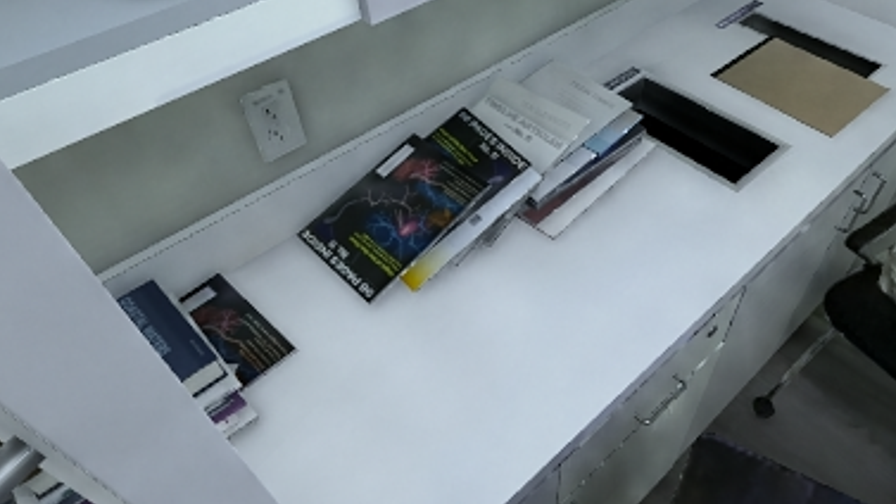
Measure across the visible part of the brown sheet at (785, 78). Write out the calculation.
True size ~ 29.2 cm
Edge pixels: (736, 57), (862, 113)
Size in the image = sqrt((862 - 736)**2 + (113 - 57)**2) = 138 px
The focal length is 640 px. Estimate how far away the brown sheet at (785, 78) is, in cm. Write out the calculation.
Distance from the camera = focal length * true size / size in the image = 640 * 29.2 / 138 = 135.4 cm
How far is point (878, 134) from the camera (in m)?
1.243
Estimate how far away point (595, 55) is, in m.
1.409
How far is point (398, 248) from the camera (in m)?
1.013
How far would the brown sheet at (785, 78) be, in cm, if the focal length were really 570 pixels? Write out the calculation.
Distance from the camera = focal length * true size / size in the image = 570 * 29.2 / 138 = 120.6 cm
